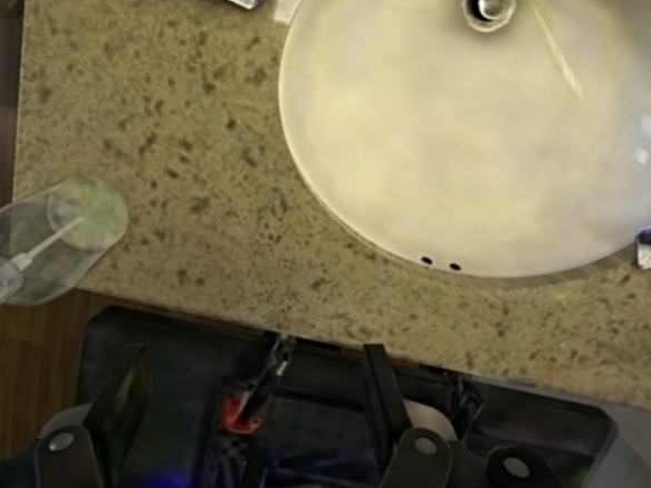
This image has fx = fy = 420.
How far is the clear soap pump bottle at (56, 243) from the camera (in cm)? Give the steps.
Physical size: about 7.4 cm
Opposite edges: (14, 201), (88, 274)
Size in pixels = sqrt((88 - 14)^2 + (274 - 201)^2) = 104 px
Distance = focal length * physical size / size in pixels = 420 * 7.4 / 104 = 29.9 cm
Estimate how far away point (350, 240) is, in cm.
41.0
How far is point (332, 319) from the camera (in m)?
0.43
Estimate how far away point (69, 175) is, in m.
0.40
